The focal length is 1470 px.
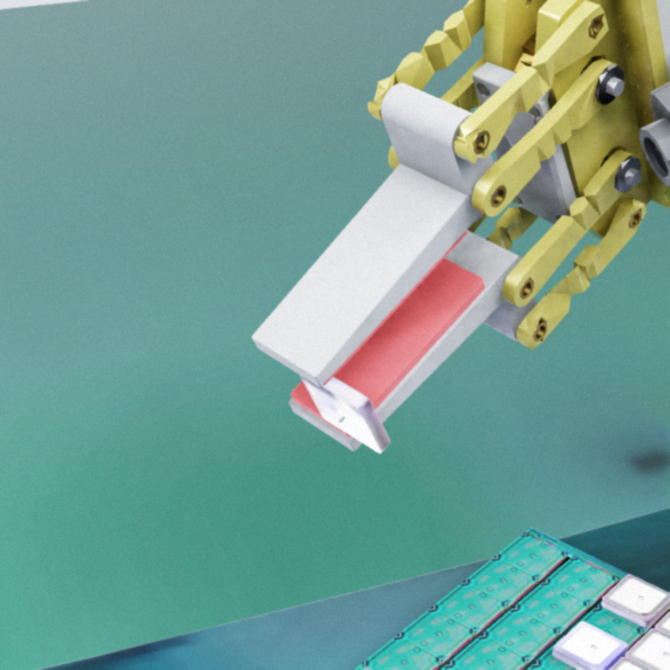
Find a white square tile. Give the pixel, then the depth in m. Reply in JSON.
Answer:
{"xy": [344, 397], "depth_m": 0.352}

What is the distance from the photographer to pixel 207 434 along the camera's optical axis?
2.093 m

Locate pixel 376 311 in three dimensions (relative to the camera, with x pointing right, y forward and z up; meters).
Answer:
(0.010, 0.357, 0.006)

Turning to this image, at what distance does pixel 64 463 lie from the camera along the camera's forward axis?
2.029 meters

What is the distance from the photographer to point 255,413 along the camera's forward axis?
214.2 cm

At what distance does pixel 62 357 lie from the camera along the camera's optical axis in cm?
228.3

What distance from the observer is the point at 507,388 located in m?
2.200

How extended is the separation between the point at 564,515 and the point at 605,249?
1.544 m

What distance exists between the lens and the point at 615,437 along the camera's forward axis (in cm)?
208.4

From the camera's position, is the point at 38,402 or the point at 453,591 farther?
the point at 38,402

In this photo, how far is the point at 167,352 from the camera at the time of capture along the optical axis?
7.536 feet

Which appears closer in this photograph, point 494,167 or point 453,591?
point 494,167

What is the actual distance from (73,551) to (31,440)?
27.2 cm

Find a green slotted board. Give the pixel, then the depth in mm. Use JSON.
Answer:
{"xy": [426, 652], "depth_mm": 558}

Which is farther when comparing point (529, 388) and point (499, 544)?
point (529, 388)

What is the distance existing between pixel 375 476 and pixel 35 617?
0.503 meters

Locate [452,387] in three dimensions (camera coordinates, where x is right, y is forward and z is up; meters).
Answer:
(0.176, 2.202, -0.079)

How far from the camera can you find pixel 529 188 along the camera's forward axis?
40.7 cm

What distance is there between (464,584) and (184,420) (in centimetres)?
155.6
